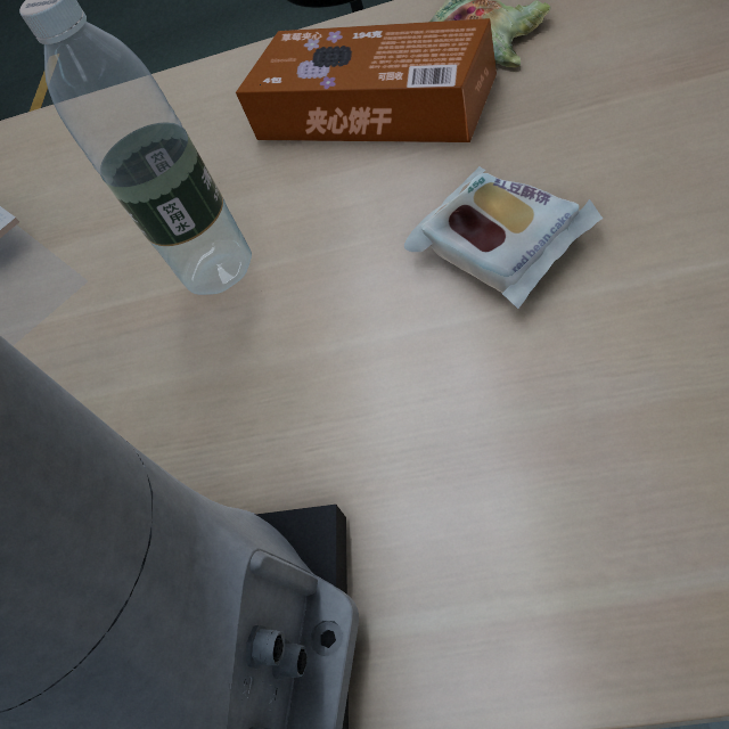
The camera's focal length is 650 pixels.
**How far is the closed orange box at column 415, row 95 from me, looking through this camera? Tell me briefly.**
20.7 inches.

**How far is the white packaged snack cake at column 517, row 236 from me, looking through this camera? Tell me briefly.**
17.1 inches.

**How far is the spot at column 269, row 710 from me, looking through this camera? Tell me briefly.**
11.4 inches.

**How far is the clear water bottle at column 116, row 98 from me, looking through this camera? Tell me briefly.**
15.0 inches.

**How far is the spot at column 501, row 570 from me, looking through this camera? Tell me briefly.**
13.7 inches.

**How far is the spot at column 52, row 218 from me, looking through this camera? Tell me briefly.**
25.2 inches.

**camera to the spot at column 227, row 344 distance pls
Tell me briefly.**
About 19.3 inches.

